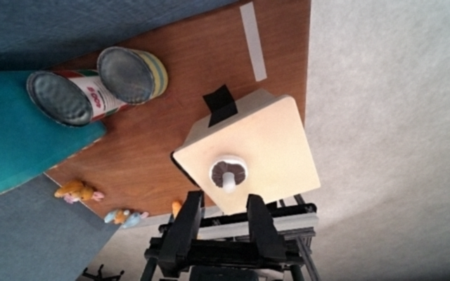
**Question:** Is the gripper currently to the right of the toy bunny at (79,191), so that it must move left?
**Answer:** Yep

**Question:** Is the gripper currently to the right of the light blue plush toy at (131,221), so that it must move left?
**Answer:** Yep

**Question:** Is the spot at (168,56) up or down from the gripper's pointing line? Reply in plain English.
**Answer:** In the end effector's frame, the vertical direction toward the spot at (168,56) is up.

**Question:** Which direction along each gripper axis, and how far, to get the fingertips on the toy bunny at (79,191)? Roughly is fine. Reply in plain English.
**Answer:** In the gripper frame, the offset from the fingertips to the toy bunny at (79,191) is 34 centimetres left, 15 centimetres down and 13 centimetres forward.

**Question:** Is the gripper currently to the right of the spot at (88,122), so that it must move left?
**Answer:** Yep

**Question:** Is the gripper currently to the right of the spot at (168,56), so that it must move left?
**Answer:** Yep

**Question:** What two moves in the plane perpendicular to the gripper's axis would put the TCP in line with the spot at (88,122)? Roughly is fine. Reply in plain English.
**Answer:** To line the gripper up with the spot at (88,122) in its own frame, it should move 17 centimetres left and 5 centimetres up.

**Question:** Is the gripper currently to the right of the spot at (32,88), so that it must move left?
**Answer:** Yep

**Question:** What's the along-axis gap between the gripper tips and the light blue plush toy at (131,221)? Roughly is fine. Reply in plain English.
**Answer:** In the pointing direction, the distance still to close between the jaws and the light blue plush toy at (131,221) is 12 centimetres.

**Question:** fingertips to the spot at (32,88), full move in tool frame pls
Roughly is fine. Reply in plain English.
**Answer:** Using the gripper's own axes, the move from the fingertips to the spot at (32,88) is 21 centimetres left, 9 centimetres up and 7 centimetres forward.

